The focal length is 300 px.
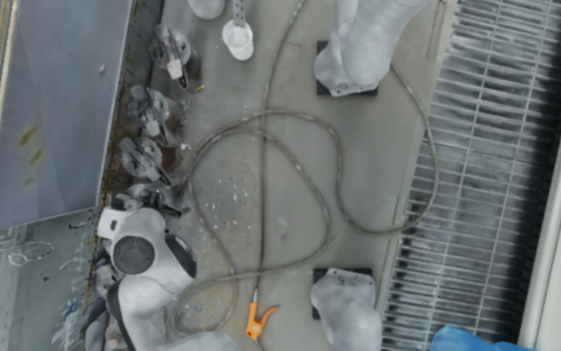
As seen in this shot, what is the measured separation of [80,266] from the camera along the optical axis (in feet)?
2.79

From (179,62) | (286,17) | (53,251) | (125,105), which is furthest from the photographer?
(286,17)

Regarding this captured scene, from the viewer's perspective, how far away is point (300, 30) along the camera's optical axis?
1.01 meters

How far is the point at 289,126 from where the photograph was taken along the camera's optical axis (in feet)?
3.39

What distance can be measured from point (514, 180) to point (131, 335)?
4.196 ft

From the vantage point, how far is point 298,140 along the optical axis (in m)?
1.04

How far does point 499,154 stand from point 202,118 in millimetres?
1047

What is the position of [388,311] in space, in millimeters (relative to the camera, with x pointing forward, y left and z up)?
(1110, -402, -500)

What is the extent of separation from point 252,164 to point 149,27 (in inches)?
20.73

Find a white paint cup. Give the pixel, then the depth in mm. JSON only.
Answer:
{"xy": [240, 55], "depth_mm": 960}

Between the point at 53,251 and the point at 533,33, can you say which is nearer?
the point at 53,251

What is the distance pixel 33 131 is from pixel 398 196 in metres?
0.98

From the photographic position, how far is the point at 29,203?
0.53 meters

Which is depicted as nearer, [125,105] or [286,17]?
[125,105]

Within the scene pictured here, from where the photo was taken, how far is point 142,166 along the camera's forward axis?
2.947 ft

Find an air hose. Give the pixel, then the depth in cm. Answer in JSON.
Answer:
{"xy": [190, 168], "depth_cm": 101.9}

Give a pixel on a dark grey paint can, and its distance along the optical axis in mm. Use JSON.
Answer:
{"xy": [178, 50], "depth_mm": 883}

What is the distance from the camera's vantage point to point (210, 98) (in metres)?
1.03

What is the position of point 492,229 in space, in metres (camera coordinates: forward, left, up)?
(1.066, -0.769, -0.194)

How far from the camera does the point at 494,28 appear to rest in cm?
102.1
